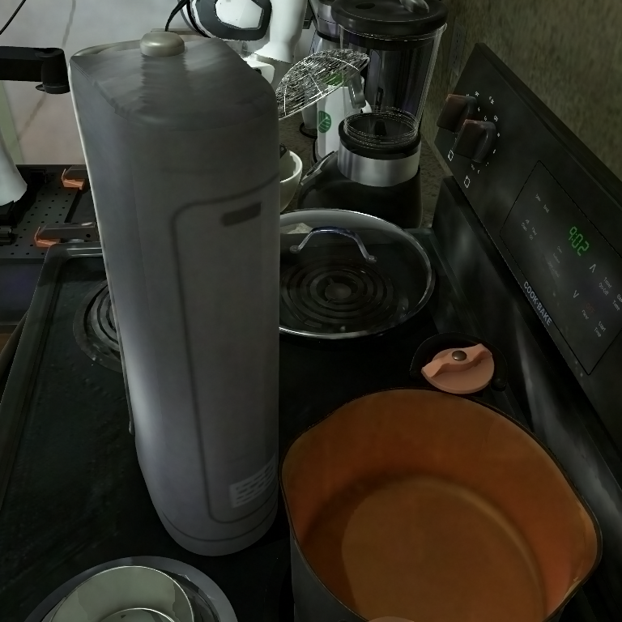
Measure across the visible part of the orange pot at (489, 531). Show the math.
Actual span ≈ 23.0 cm
Opposite edges: (277, 477), (570, 477)
Span in pixels = 570 − 277 = 293 px
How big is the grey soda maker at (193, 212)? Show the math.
Actual span ≈ 43.1 cm
Opposite edges: (162, 31), (252, 544)
Span in pixels = √((252 − 162)² + (544 − 31)²) = 521 px
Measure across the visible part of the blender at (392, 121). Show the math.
Actual span ≈ 23.0 cm
Opposite edges: (392, 35), (392, 186)
Span in pixels = 186 − 35 = 151 px
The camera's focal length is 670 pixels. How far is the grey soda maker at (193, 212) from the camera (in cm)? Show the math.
Distance = focal length × actual span ÷ span in pixels = 670 × 43.1 ÷ 521 = 55.4 cm
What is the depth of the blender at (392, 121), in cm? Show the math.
Distance = focal length × actual span ÷ span in pixels = 670 × 23.0 ÷ 151 = 102.1 cm
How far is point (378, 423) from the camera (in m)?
0.614
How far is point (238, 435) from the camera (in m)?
0.530
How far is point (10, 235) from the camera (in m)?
1.175
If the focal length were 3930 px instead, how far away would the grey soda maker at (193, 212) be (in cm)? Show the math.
Distance = focal length × actual span ÷ span in pixels = 3930 × 43.1 ÷ 521 = 325.1 cm
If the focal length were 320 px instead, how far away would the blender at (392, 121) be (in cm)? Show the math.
Distance = focal length × actual span ÷ span in pixels = 320 × 23.0 ÷ 151 = 48.7 cm
